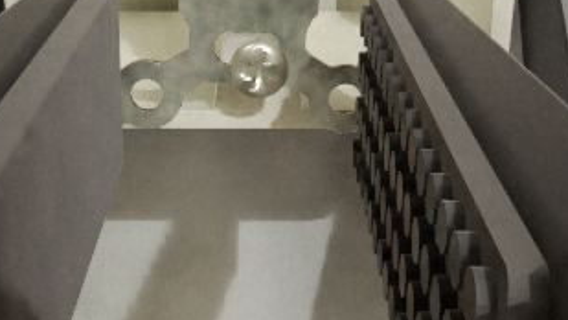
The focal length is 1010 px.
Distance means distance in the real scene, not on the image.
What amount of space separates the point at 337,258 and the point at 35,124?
12.8cm

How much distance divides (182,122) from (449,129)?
0.213ft

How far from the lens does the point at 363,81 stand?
10.1 centimetres

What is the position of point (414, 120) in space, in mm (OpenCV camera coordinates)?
(9, -3, 72)

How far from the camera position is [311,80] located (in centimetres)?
12.3

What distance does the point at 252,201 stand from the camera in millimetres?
184

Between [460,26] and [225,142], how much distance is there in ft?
0.318

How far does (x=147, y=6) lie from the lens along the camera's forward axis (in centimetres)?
16.7

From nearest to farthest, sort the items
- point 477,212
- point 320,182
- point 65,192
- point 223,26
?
point 477,212
point 65,192
point 223,26
point 320,182

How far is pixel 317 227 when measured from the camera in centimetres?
18.6

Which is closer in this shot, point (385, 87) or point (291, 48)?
point (385, 87)

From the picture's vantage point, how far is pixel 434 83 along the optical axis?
0.074m

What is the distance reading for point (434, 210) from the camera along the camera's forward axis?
6.1 centimetres

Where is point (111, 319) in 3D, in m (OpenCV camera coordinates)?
(-0.033, 0.030, 0.193)

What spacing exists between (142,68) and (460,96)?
0.060 meters

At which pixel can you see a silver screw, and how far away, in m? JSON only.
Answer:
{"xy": [254, 72], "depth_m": 0.117}

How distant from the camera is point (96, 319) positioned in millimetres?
193

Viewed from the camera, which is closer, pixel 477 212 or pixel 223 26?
pixel 477 212
